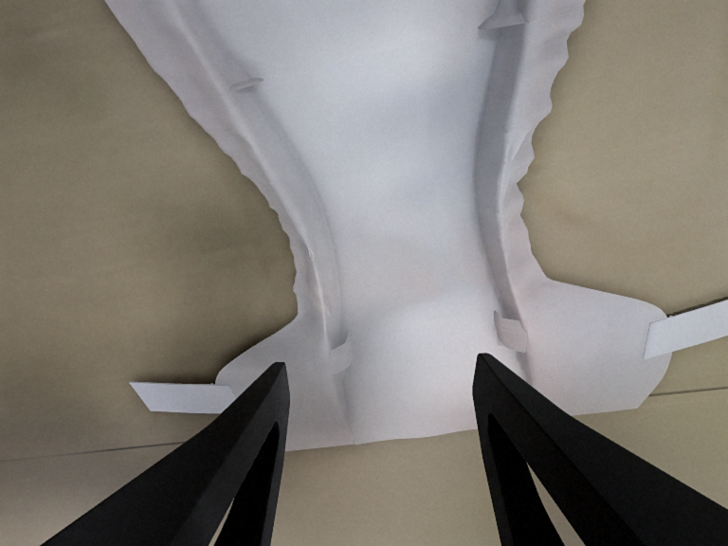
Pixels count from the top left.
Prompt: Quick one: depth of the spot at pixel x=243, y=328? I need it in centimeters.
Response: 22 centimeters.

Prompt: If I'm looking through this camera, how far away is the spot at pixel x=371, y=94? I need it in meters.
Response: 0.15 meters.

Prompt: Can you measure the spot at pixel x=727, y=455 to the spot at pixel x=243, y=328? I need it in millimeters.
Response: 305 millimeters.

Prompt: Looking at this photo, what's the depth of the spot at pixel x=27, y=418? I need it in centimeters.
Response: 26 centimeters.

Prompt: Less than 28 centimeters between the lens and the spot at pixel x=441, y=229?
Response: Yes.

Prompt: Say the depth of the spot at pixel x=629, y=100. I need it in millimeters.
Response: 154 millimeters.

